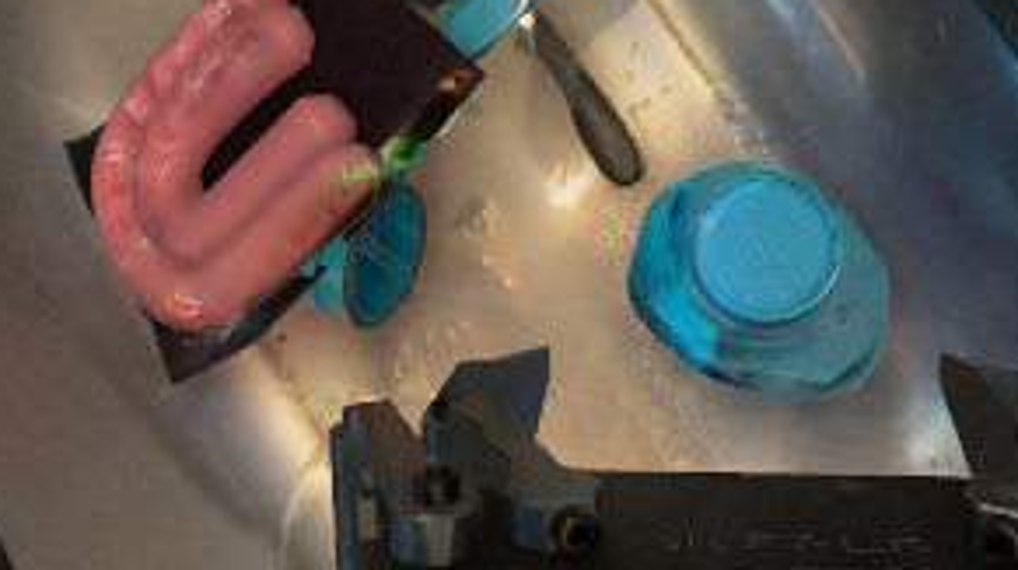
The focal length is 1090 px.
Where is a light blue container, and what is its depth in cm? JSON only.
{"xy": [711, 260], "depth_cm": 35.1}
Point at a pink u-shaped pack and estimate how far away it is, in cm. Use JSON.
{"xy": [208, 162], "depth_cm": 42.7}
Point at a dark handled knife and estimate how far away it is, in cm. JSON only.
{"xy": [620, 169], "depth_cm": 45.1}
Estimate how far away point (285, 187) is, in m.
0.39
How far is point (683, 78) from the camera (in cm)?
47.0
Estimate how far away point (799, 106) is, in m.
0.46
